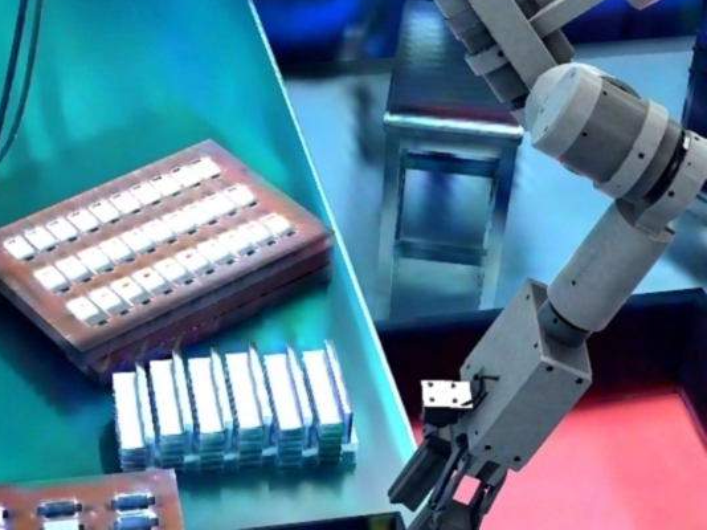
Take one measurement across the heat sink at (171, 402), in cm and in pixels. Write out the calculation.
Actual size ≈ 10.4 cm
Edge pixels: (165, 360), (183, 475)
Size in pixels = √((183 - 165)² + (475 - 360)²) = 116 px
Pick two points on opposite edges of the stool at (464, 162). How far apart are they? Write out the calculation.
Actual size ≈ 17.3 cm
Edge pixels: (385, 159), (514, 164)
Size in pixels = √((514 - 385)² + (164 - 159)²) = 129 px
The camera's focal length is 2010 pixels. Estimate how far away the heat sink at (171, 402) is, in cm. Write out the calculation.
Depth = focal length × actual size / size in pixels = 2010 × 10.4 / 116 = 180.2 cm
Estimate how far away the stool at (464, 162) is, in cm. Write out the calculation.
Depth = focal length × actual size / size in pixels = 2010 × 17.3 / 129 = 269.6 cm
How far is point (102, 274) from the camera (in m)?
1.807
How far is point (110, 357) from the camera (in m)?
1.748
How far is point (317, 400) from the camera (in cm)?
168.9
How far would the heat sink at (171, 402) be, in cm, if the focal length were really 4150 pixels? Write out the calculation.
Depth = focal length × actual size / size in pixels = 4150 × 10.4 / 116 = 372.1 cm
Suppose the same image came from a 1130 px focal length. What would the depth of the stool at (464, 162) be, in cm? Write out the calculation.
Depth = focal length × actual size / size in pixels = 1130 × 17.3 / 129 = 151.5 cm
